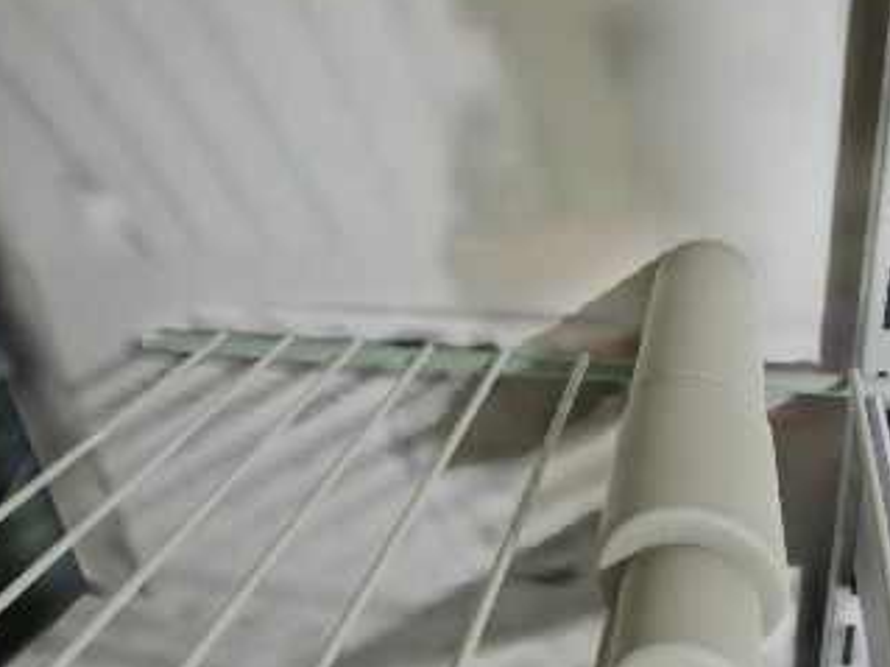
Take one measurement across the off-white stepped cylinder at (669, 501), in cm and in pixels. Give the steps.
Actual span ≈ 3.1 cm
Opposite edges: (603, 508), (777, 491)
Span in the image = sqrt((777 - 603)^2 + (508 - 491)^2) = 175 px
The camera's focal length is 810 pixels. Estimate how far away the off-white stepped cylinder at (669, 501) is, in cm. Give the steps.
Depth = focal length * actual span / span in the image = 810 * 3.1 / 175 = 14.3 cm
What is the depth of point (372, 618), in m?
0.351
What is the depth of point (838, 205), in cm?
22.7
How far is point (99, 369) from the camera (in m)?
0.327
